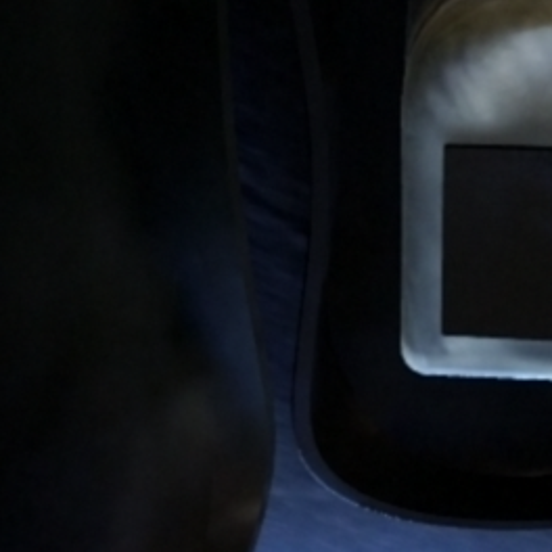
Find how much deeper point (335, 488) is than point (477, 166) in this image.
67 millimeters
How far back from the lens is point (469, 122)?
149 millimeters
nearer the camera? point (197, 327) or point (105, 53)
Point (105, 53)
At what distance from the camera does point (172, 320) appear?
194 millimeters
